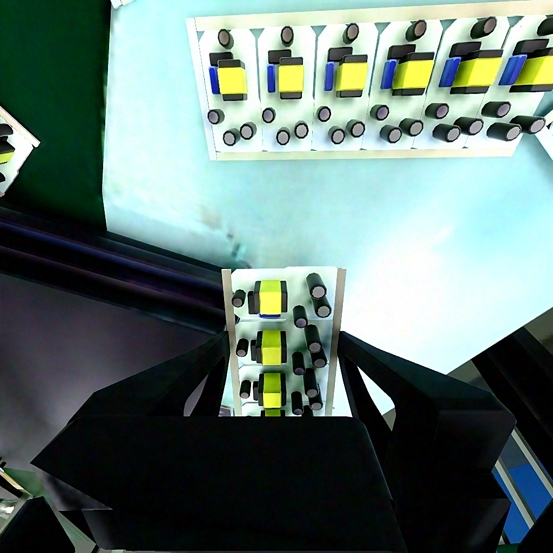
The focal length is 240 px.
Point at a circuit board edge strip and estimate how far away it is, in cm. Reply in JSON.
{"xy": [336, 325], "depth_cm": 13.1}
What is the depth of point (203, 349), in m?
0.098
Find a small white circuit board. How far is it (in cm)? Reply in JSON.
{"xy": [261, 339], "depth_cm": 12.5}
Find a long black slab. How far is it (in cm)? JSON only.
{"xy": [65, 262], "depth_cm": 16.0}
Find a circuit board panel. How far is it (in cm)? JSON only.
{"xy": [508, 83], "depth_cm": 11.8}
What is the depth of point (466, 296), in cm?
21.1
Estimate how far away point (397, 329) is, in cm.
24.2
